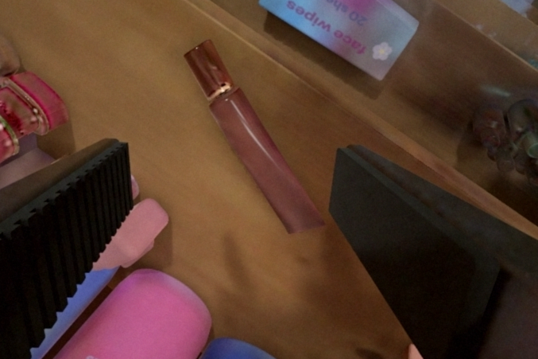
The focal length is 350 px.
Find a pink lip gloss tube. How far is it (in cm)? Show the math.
Pixel: (245, 136)
Endpoints: (250, 174), (281, 154)
Span in pixels = √((281 − 250)² + (174 − 154)²) = 37 px
Physical span ≈ 2.0 cm
Distance = focal length × physical span ÷ span in pixels = 350 × 2.0 ÷ 37 = 18.9 cm
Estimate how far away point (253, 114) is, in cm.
17.6
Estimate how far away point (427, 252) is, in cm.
5.4
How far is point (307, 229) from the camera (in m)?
0.21
